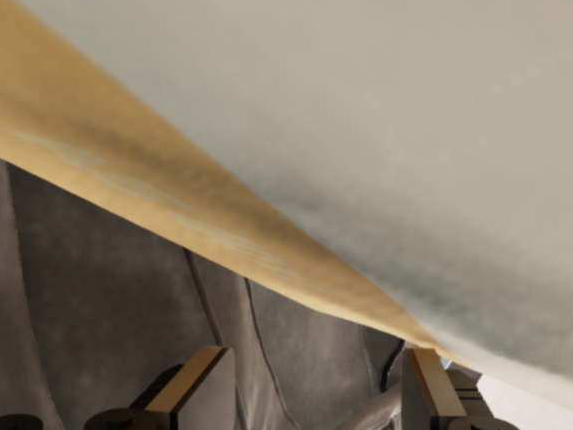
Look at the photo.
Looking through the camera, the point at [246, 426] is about 0.18 m away.
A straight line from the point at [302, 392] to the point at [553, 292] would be 0.22 m long.
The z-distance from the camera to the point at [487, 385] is 0.49 m.
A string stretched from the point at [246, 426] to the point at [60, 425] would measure 0.06 m.
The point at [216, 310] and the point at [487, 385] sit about 0.38 m from each other.
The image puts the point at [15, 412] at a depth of 0.13 m.
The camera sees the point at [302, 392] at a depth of 0.26 m.
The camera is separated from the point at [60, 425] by 0.14 m.
